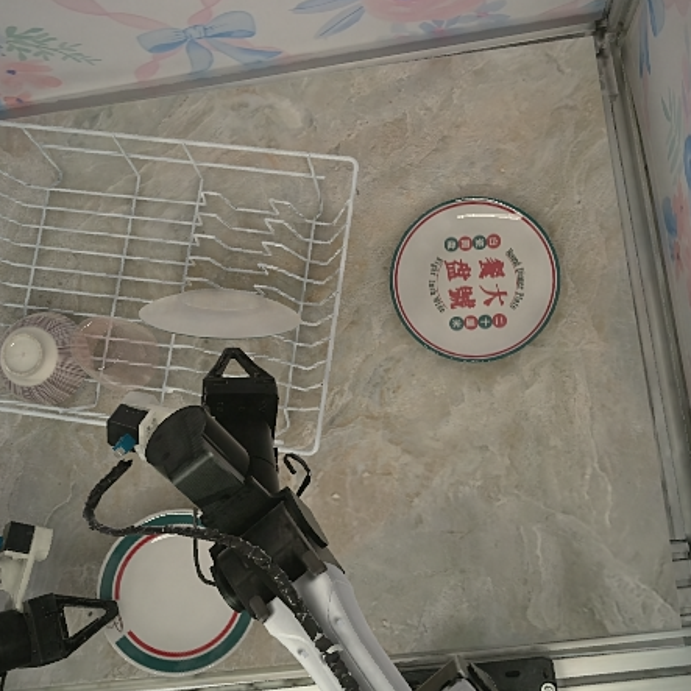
| the white plate located at (234, 308) ↔ the pink clear glass located at (105, 339) distance | 14.7 cm |
| the spot at pixel (602, 651) ↔ the spot at pixel (86, 197) distance | 81.7 cm |
| the spot at pixel (356, 593) ↔ the spot at pixel (58, 552) distance | 35.8 cm |
| the spot at pixel (634, 376) ↔ the spot at pixel (487, 599) distance | 30.3 cm |
| camera range to the pink clear glass located at (105, 339) | 105.1 cm |
| the spot at pixel (487, 599) camera range | 107.5 cm |
